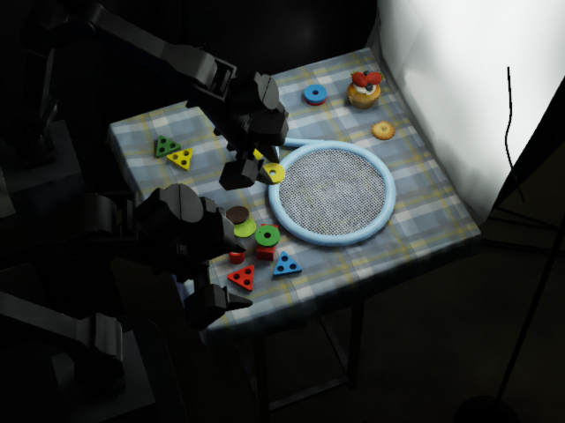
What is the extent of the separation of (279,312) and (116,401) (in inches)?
12.11

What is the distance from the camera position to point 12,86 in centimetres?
224.5

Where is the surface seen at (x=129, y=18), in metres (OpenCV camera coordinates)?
(-0.339, -0.429, 2.152)

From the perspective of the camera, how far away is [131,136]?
187.7 centimetres

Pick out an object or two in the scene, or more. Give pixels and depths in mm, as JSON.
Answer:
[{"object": "yellow triangle", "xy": [179, 159], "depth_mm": 1831}, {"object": "small tan cookie", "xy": [383, 131], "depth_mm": 1860}, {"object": "blue triangle", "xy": [284, 264], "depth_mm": 1692}, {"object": "red triangle", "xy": [239, 281], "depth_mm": 1675}, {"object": "yellow disc", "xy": [278, 170], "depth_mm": 1713}, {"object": "blue racket", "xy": [368, 157], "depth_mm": 1814}]

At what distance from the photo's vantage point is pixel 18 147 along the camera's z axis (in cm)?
177.5

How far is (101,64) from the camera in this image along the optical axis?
7.351 ft

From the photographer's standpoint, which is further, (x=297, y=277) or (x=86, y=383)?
(x=297, y=277)

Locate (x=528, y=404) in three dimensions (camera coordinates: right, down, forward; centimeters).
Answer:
(59.3, 46.8, 234.4)

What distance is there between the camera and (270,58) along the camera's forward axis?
2.452 metres

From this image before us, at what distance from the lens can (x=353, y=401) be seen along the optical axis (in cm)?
235.8

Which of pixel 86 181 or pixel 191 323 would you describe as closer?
pixel 191 323

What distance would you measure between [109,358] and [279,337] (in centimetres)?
104.3

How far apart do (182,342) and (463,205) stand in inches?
37.99

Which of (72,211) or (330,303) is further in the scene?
(330,303)

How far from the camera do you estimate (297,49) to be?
8.026 ft

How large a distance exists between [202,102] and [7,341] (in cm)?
102.5

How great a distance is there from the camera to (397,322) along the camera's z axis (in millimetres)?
2480
